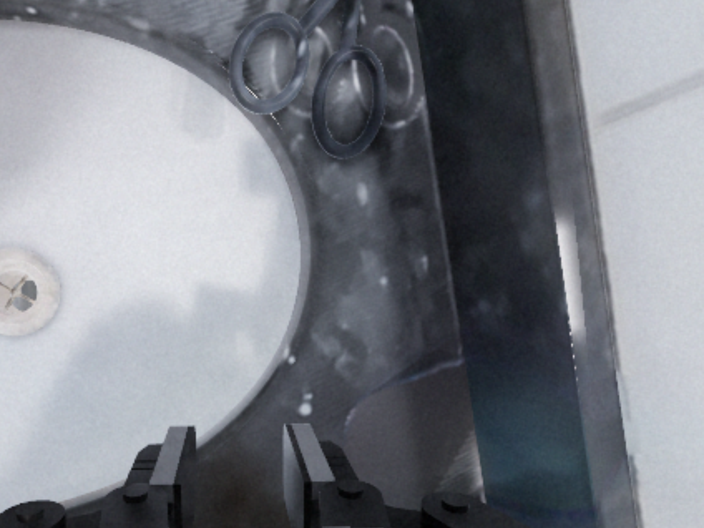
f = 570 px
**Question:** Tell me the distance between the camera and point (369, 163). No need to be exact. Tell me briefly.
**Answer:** The depth of point (369, 163) is 31 cm.

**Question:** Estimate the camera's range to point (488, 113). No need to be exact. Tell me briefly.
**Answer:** Point (488, 113) appears at a camera distance of 29 cm.

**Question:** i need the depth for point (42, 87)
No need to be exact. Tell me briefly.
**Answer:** The picture puts point (42, 87) at a depth of 30 cm.

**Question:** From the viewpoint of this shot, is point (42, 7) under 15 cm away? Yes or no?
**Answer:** no

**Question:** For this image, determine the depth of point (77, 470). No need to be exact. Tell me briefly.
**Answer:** The z-distance from the camera to point (77, 470) is 28 cm.

